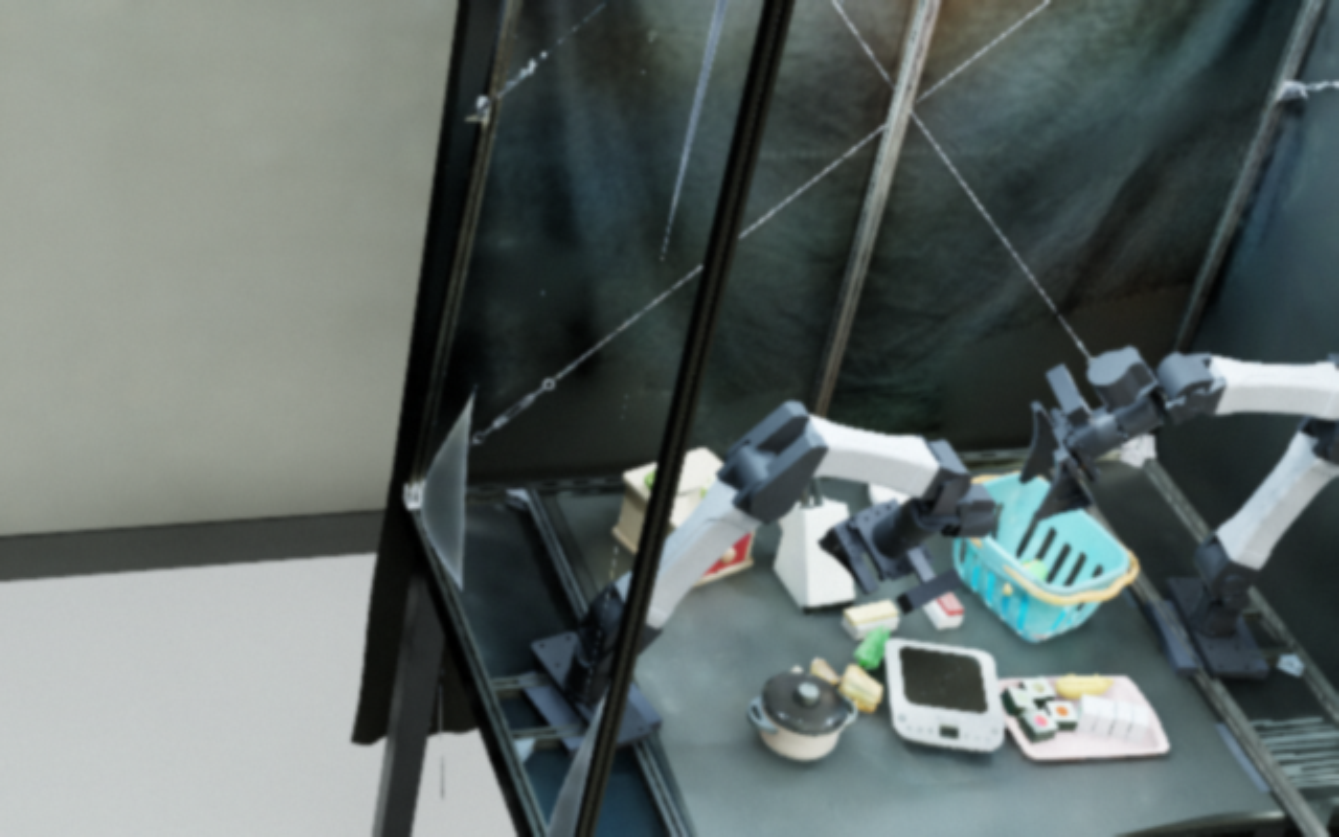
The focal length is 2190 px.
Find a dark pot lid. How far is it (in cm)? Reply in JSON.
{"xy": [802, 699], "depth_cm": 279.4}
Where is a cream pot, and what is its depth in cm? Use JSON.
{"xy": [793, 750], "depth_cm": 279.1}
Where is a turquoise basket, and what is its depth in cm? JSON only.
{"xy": [1030, 609], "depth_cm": 303.6}
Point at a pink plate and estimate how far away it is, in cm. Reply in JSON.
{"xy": [1065, 748], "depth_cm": 292.2}
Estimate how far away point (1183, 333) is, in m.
3.37
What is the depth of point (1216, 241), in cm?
326.9
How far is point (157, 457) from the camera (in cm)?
385.6
